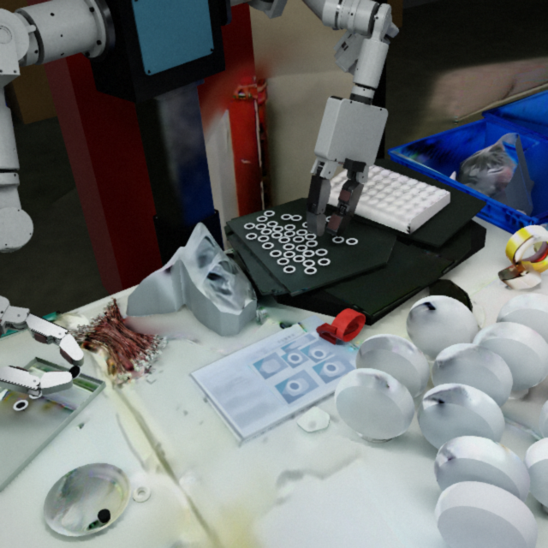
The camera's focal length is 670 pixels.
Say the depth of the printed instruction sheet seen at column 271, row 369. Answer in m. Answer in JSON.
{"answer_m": 1.30}
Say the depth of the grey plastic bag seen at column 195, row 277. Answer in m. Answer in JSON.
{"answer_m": 1.42}
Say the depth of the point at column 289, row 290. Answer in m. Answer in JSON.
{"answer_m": 1.40}
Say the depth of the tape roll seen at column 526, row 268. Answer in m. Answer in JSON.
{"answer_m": 1.46}
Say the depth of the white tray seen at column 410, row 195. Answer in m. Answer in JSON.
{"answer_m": 1.59}
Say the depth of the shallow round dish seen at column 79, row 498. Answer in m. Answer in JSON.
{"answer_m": 1.08}
